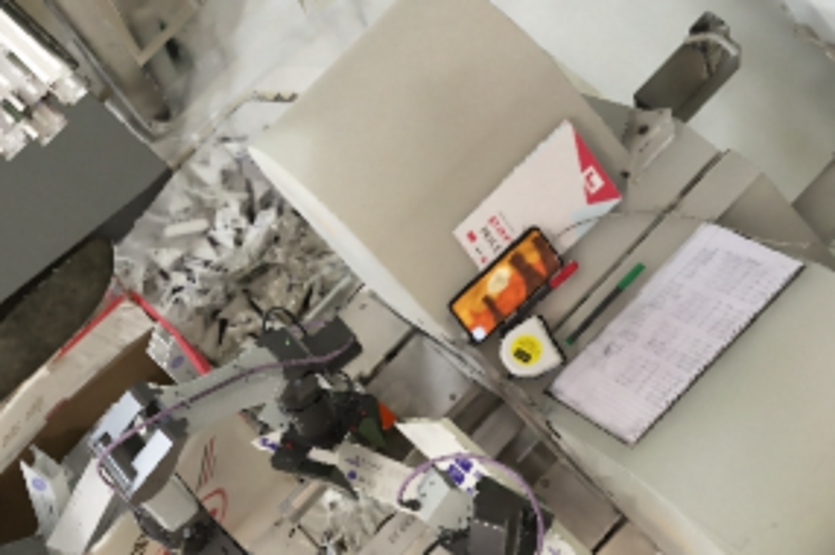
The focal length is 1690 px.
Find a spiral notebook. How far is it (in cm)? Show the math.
Position in the image: (696, 331)
Endpoints: (587, 420), (757, 242)
Apparent span = sqrt((757 - 587)^2 + (420 - 242)^2) = 246 px
Actual span ≈ 30.5 cm
Depth = focal length * actual span / apparent span = 1690 * 30.5 / 246 = 209.5 cm
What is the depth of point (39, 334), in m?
3.508
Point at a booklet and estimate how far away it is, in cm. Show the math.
Position in the image: (570, 197)
Endpoints: (479, 268), (594, 157)
Apparent span = sqrt((594 - 479)^2 + (268 - 157)^2) = 160 px
Actual span ≈ 21.1 cm
Depth = focal length * actual span / apparent span = 1690 * 21.1 / 160 = 222.9 cm
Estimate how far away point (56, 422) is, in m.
3.172
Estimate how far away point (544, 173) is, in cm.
220.0
